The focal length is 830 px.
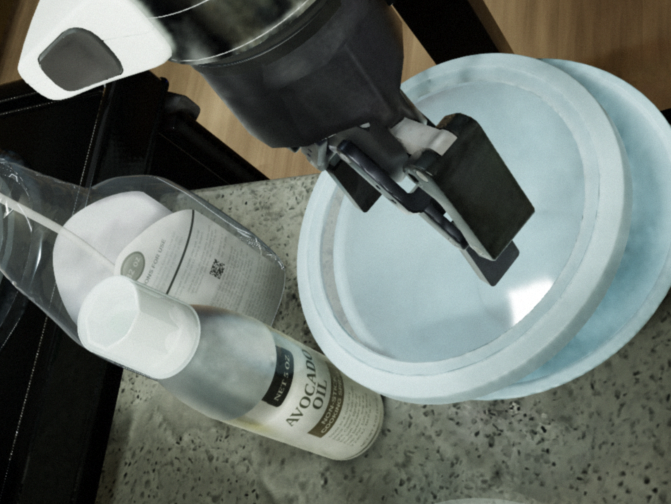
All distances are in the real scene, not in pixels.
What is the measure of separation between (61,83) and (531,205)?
184mm

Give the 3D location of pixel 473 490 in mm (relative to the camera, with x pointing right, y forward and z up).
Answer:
(75, 455, -129)

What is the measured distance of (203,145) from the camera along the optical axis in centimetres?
72.5

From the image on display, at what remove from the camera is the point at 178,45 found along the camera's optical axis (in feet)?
0.898

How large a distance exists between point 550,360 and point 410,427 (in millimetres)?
97

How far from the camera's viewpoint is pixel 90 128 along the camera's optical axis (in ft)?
2.152

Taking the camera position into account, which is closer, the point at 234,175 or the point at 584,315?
the point at 584,315

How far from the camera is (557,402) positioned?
1.476 ft

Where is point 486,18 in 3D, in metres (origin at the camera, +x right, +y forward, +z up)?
(0.186, 1.020, 0.286)

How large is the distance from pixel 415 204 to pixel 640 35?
130.6 cm

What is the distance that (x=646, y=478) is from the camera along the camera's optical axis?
41.5 centimetres

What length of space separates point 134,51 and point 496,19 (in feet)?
4.859

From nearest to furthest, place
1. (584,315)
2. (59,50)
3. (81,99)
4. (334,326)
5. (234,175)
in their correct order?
(59,50)
(584,315)
(334,326)
(81,99)
(234,175)

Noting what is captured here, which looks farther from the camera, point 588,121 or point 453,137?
point 588,121

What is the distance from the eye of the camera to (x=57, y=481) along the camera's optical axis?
0.560m

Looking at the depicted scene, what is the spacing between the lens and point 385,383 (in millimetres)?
402

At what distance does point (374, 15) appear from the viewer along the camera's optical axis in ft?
0.978
